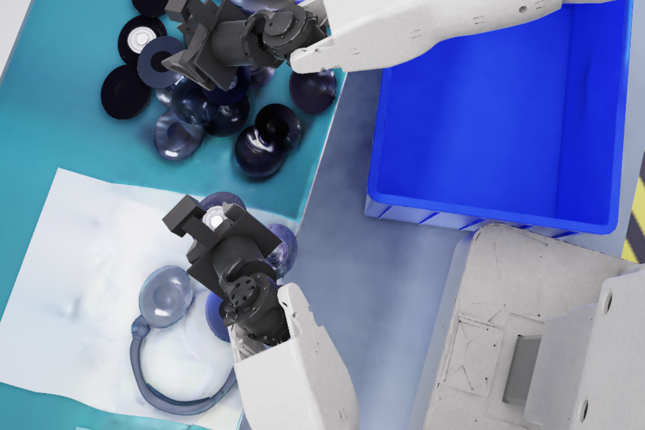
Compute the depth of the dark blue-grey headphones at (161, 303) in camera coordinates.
It's roughly 4 feet from the lens.

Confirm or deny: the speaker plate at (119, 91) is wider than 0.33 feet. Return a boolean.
false

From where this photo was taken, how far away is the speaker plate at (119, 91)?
5 feet, roughly.

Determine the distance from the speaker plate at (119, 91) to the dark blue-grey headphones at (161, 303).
The distance is about 1 foot.

